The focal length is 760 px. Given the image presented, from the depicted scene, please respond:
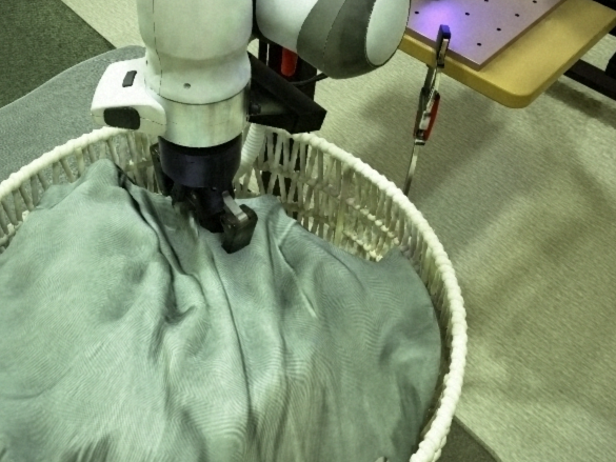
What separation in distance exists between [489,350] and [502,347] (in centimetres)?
3.2

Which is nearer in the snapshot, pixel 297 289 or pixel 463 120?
pixel 297 289

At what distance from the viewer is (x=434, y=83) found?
3.334 ft

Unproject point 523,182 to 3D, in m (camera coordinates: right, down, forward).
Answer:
(0.550, -0.123, 1.946)

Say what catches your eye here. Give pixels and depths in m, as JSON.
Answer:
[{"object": "white woven basket", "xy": [443, 402], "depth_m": 0.660}]

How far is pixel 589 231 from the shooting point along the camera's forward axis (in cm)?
185.0

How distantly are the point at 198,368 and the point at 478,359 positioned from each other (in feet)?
3.468

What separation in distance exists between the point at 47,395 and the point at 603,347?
1.292 metres

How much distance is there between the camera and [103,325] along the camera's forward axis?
0.675 m

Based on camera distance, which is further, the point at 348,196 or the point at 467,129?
the point at 467,129

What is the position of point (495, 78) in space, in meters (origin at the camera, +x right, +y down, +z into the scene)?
(0.242, -0.197, 0.987)

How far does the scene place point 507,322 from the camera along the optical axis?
5.401 ft

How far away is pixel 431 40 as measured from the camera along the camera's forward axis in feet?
3.327

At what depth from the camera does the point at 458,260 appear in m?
1.753

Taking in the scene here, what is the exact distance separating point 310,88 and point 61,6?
55.8 centimetres

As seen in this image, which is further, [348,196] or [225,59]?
[348,196]

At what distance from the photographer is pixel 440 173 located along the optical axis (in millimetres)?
1944

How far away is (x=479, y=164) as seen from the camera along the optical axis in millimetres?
1978
